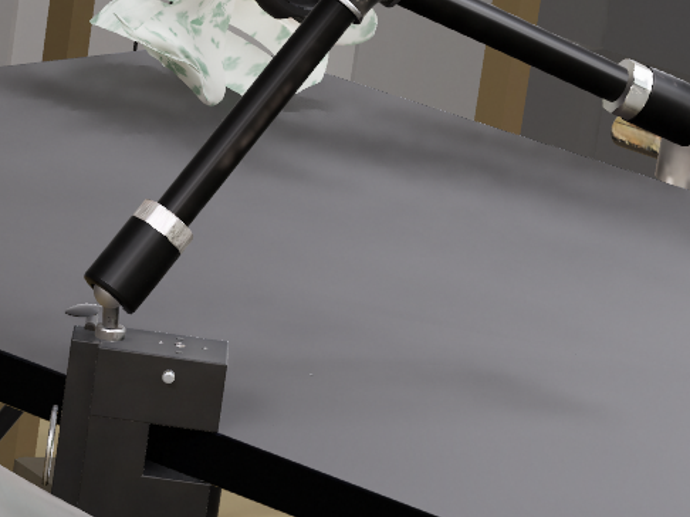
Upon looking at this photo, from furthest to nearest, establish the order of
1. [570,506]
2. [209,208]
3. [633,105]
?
[209,208], [633,105], [570,506]

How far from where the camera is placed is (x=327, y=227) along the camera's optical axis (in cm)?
292.3

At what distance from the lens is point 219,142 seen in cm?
250.3

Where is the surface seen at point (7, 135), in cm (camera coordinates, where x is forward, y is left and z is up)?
(303.2, 20.4, 7.4)

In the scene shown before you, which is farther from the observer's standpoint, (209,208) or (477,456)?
(209,208)

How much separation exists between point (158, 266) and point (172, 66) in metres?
0.629

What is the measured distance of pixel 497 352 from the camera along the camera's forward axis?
8.897 feet

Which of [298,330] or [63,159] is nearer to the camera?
[298,330]

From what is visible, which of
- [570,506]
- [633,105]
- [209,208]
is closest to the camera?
[570,506]

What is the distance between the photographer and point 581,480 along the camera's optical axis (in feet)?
8.212

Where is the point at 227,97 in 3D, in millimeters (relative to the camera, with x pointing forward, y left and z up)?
(3214, 75, 103)

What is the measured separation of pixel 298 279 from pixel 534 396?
21.6 cm

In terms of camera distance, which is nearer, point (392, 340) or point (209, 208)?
point (392, 340)

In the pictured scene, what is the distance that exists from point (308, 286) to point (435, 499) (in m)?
0.372

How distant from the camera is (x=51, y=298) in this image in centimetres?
269.1

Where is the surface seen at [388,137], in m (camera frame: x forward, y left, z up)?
(3.169, -0.027, 0.077)

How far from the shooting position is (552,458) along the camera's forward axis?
99.78 inches

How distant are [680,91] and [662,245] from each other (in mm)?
372

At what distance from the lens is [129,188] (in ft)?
9.675

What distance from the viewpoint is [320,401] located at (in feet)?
8.447

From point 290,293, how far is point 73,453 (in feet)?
0.972

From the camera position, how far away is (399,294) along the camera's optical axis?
280.1cm

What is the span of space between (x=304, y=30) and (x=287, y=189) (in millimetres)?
487
